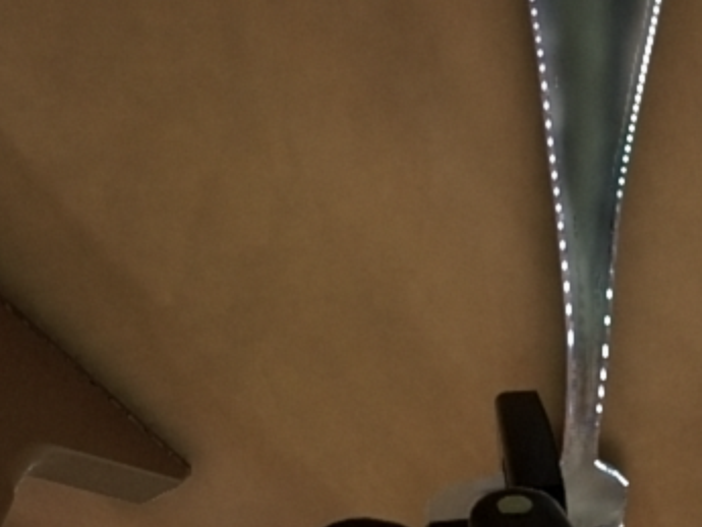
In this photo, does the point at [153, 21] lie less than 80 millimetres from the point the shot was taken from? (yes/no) no
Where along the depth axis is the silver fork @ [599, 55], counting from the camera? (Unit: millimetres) 179 millimetres
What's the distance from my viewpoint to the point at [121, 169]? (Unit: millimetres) 201 millimetres
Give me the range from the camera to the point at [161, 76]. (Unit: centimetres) 19 centimetres
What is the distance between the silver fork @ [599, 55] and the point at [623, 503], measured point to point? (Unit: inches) 5 inches
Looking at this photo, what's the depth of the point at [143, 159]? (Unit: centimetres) 20 centimetres
